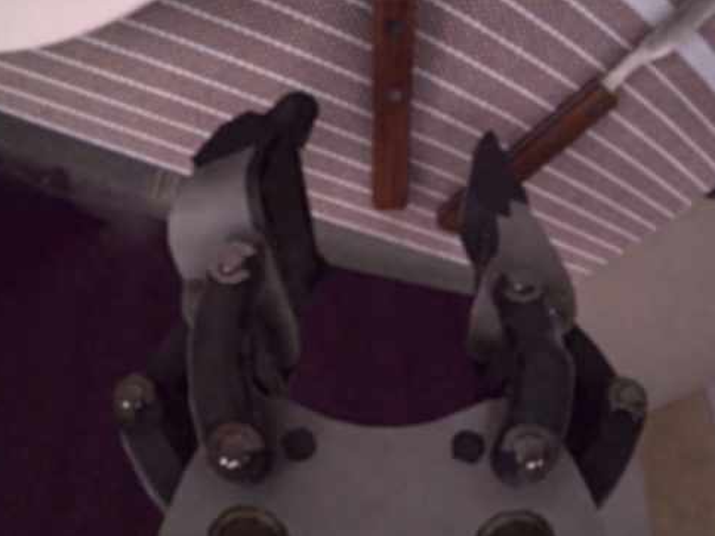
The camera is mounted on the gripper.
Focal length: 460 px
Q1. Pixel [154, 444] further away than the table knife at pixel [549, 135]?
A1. no

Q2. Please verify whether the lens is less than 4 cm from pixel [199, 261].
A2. no

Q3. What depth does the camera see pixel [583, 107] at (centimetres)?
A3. 14.4

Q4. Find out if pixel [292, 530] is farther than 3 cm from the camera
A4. yes

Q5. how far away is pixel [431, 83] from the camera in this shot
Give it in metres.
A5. 0.150

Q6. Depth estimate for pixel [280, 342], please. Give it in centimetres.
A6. 10.2

